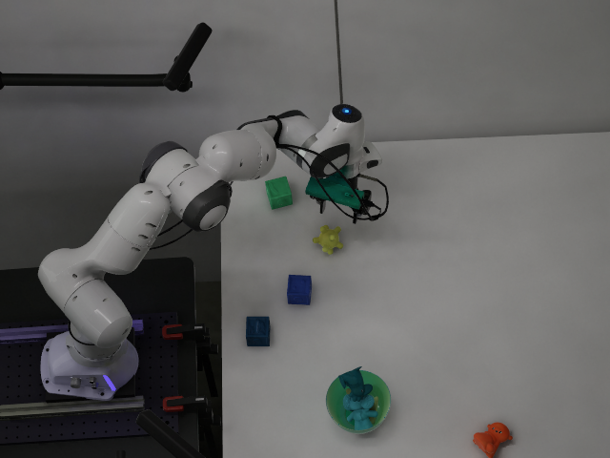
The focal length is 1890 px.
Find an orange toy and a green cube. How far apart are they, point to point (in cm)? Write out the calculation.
Orange toy: pixel (489, 444), depth ≈ 430.0 cm
Green cube: pixel (278, 198), depth ≈ 463.6 cm
Offset across the image ≈ 74.3 cm
Depth offset = 463.6 − 430.0 = 33.6 cm
Total distance = √(offset across the image² + depth offset²) = √(74.3² + 33.6²) = 81.5 cm
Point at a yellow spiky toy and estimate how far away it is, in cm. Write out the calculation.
Location: (331, 239)
Edge pixels: (312, 239), (339, 239)
Size in pixels = 339 − 312 = 27 px
True size ≈ 6.4 cm
Distance from the camera = focal length × true size / size in pixels = 1890 × 6.4 / 27 = 448.0 cm
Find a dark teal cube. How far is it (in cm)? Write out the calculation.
Location: (260, 331)
Edge pixels: (258, 316), (258, 346)
Size in pixels = 346 − 316 = 30 px
True size ≈ 7.1 cm
Distance from the camera = focal length × true size / size in pixels = 1890 × 7.1 / 30 = 447.3 cm
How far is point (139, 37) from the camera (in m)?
4.327
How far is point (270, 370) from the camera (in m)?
4.466
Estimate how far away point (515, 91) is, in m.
4.563
